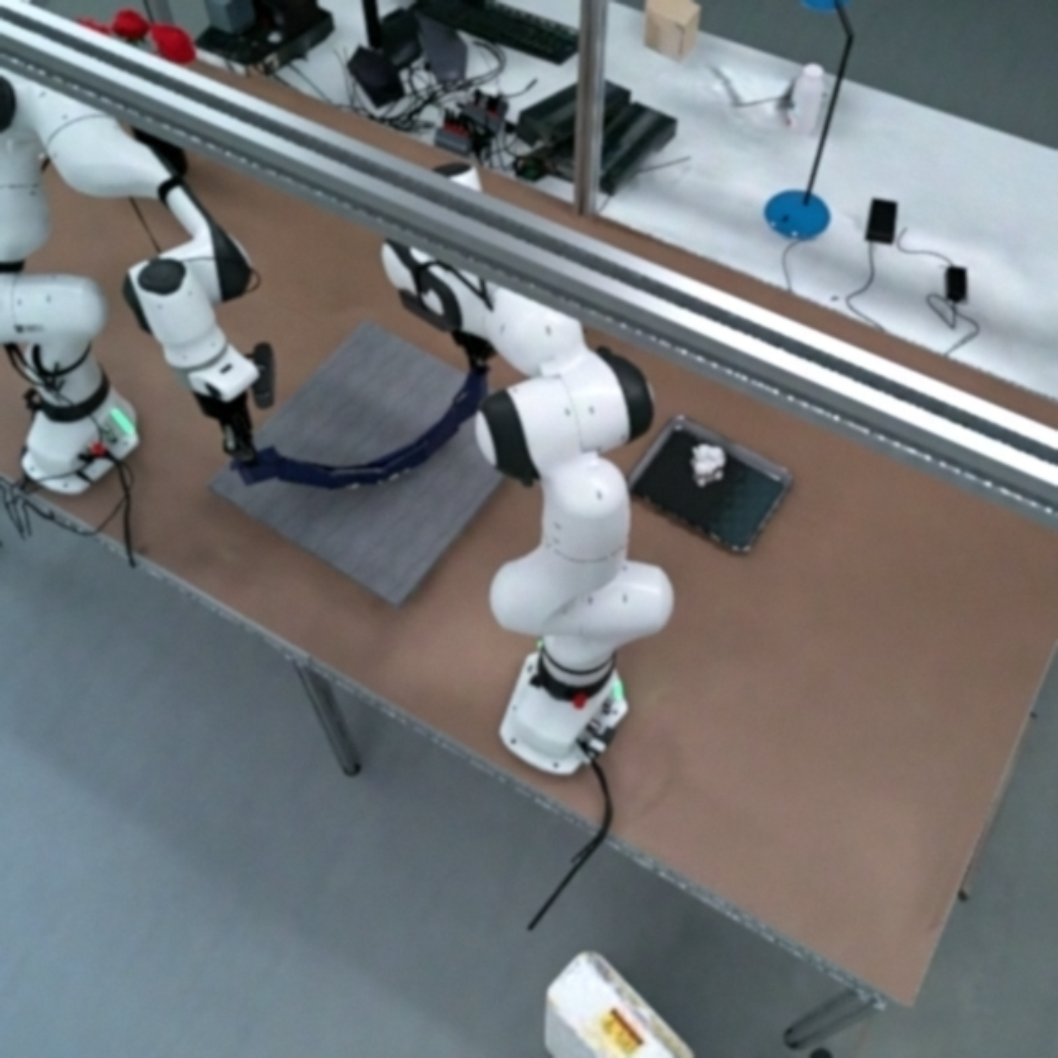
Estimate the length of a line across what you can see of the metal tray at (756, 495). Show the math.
Physical span: about 26.3 cm
Edges: (648, 447), (771, 515)
Span in the image = sqrt((771 - 648)^2 + (515 - 447)^2) = 141 px
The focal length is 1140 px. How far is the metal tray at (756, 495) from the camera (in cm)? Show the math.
Distance = focal length * physical span / span in the image = 1140 * 26.3 / 141 = 212.6 cm
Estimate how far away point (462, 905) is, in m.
2.50
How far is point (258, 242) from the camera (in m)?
2.44
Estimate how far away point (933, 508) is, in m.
2.10
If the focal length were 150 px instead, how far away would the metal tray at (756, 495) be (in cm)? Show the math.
Distance = focal length * physical span / span in the image = 150 * 26.3 / 141 = 28.0 cm
